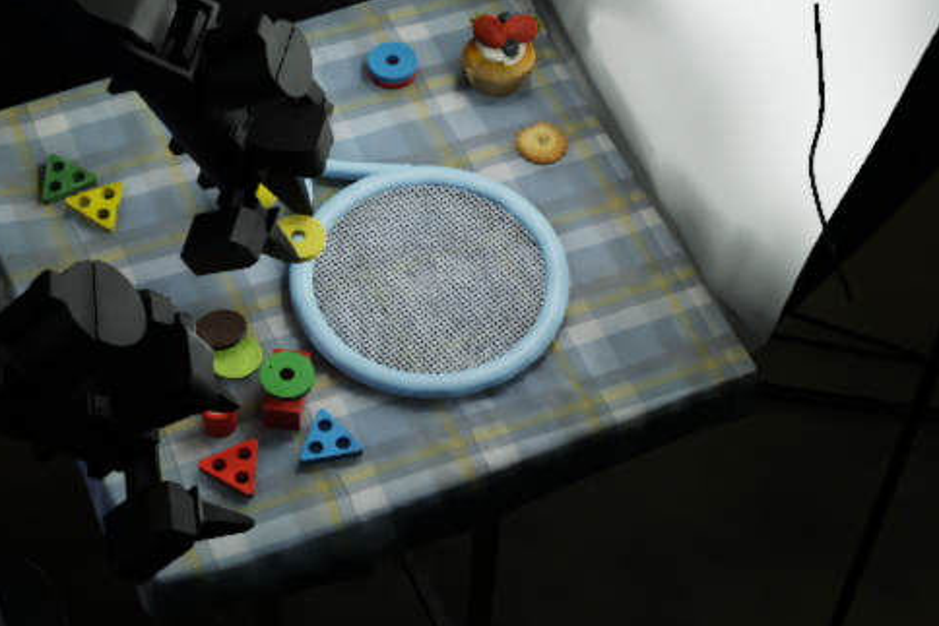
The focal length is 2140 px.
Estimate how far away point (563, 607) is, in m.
2.449
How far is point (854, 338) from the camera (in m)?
2.599
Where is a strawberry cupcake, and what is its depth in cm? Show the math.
Position in the image: (513, 47)
Opposite edges: (497, 98), (504, 12)
Size in pixels = sqrt((504 - 497)**2 + (98 - 12)**2) = 86 px
Real size ~ 7.6 cm
Distance from the camera = focal length * real size / size in pixels = 2140 * 7.6 / 86 = 189.1 cm
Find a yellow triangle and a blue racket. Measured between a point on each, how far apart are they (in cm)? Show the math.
Yellow triangle: at (94, 206), depth ~ 183.1 cm
Blue racket: at (509, 202), depth ~ 181.4 cm
Gap across the image ~ 35.5 cm
Depth gap = 183.1 - 181.4 = 1.7 cm
Straight-line distance = sqrt(gap across the image**2 + depth gap**2) = sqrt(35.5**2 + 1.7**2) = 35.5 cm
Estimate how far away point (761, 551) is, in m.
2.486
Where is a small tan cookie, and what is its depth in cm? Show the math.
Position in the image: (542, 146)
Opposite edges: (516, 143), (567, 143)
Size in pixels = 567 - 516 = 51 px
Real size ~ 4.5 cm
Distance from the camera = focal length * real size / size in pixels = 2140 * 4.5 / 51 = 188.8 cm
